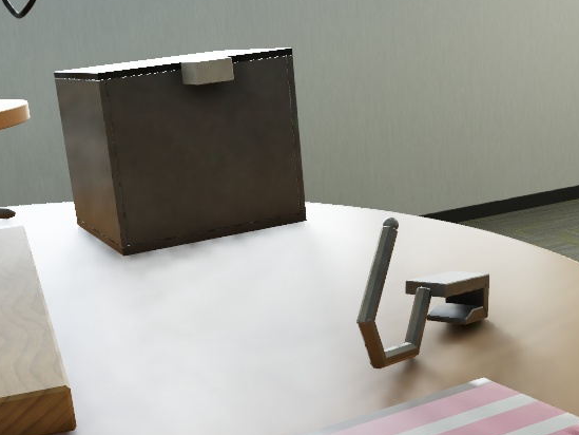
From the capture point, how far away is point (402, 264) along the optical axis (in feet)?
1.15

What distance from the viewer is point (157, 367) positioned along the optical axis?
26.5cm

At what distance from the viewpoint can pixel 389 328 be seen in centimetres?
28.2

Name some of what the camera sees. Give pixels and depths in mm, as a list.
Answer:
- bin (223, 120): 414 mm
- hook (471, 292): 281 mm

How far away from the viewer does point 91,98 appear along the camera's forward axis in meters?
0.41

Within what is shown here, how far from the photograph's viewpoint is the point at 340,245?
38.8 centimetres

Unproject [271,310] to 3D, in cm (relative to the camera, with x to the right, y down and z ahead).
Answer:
(-0.6, 3.1, 30.9)

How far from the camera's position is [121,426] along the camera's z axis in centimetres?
22.7

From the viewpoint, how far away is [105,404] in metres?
0.24

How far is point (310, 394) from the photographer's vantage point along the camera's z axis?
23.7 cm
